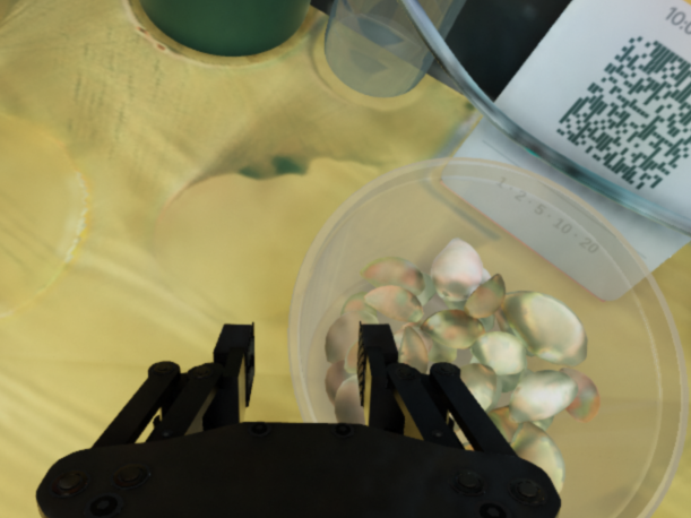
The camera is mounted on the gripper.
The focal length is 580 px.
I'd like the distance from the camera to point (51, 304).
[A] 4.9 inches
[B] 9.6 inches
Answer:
[B] 9.6 inches
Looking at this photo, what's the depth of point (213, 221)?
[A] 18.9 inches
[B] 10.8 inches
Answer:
[B] 10.8 inches
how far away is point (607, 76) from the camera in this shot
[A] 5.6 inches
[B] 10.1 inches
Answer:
[B] 10.1 inches
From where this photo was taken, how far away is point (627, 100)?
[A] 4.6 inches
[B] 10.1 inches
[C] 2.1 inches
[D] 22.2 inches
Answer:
[B] 10.1 inches
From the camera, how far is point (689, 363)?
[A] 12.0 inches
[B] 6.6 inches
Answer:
[A] 12.0 inches
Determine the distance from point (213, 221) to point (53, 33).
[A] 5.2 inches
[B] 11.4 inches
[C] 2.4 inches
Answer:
[A] 5.2 inches
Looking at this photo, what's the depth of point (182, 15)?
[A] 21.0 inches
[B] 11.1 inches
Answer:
[B] 11.1 inches
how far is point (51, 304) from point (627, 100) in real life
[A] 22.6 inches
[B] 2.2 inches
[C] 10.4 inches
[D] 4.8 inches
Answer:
[C] 10.4 inches
